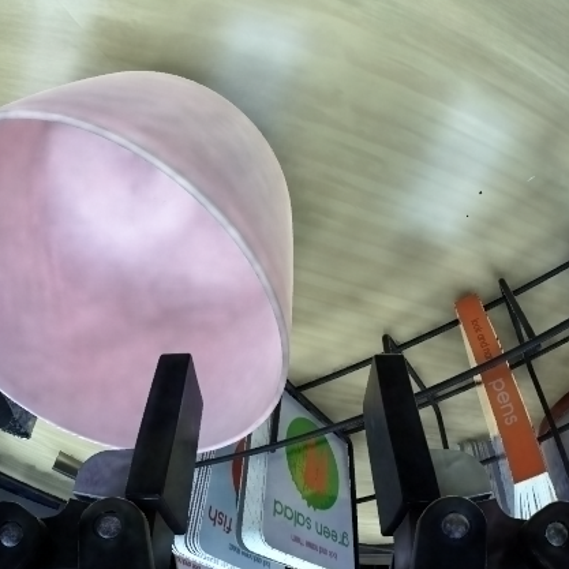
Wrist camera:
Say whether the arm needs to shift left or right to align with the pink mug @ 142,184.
left
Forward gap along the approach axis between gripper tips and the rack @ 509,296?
6.5 cm
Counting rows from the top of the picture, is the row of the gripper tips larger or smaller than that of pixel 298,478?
smaller
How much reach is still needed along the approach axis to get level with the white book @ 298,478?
3.4 cm
